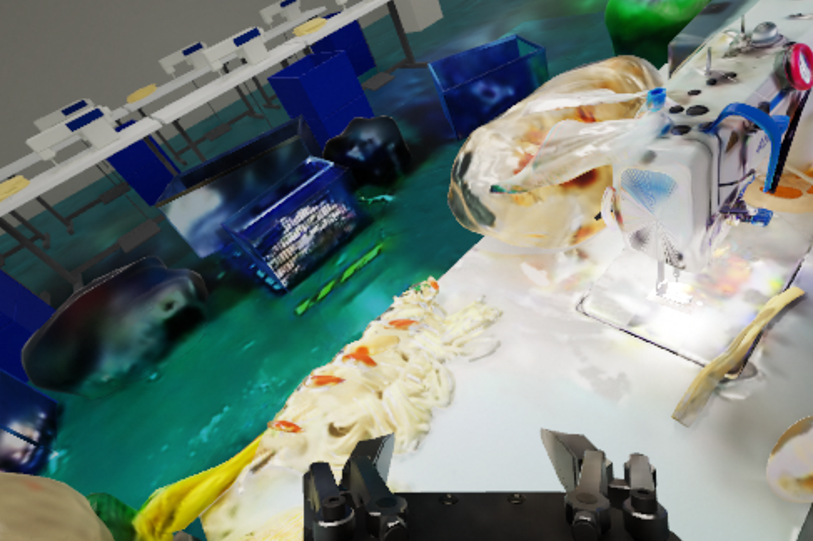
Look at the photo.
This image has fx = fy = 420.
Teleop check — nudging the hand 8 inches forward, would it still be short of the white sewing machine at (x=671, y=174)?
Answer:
No.
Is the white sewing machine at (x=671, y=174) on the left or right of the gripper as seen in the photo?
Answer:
Pretty sure it's right.
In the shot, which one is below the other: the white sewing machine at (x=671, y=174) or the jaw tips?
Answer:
In the shot, the jaw tips are below the white sewing machine at (x=671, y=174).
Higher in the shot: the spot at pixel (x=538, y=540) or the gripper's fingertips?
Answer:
In the shot, the gripper's fingertips appear higher than the spot at pixel (x=538, y=540).
